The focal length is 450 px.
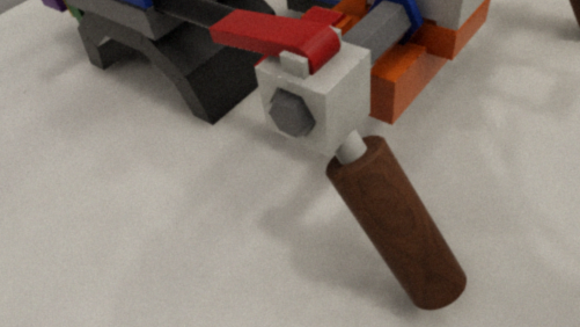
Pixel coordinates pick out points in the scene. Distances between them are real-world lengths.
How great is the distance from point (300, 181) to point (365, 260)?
2.61 inches

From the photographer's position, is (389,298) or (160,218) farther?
(160,218)

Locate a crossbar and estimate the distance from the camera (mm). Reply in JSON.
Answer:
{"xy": [394, 15], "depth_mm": 182}

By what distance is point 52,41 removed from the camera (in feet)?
1.413

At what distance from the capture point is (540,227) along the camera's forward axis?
0.761ft

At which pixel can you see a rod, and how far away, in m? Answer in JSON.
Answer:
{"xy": [195, 11], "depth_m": 0.259}

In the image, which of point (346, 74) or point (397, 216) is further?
point (397, 216)

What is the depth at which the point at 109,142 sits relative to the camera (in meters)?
0.323

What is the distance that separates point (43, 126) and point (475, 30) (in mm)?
306

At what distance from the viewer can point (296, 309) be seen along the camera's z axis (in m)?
0.220

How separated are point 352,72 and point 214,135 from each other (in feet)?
0.584

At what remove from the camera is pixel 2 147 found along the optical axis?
33.4 centimetres

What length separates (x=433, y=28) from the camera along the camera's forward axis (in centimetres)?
18.9

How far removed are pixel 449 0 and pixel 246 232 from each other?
156mm

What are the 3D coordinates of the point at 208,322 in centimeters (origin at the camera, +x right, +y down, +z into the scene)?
(-4.0, 7.8, 22.1)

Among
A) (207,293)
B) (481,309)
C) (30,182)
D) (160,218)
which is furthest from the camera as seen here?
(30,182)

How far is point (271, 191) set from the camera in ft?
0.893

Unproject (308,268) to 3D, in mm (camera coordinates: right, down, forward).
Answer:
(10, 55, 234)

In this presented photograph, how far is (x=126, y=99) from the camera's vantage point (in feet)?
1.162
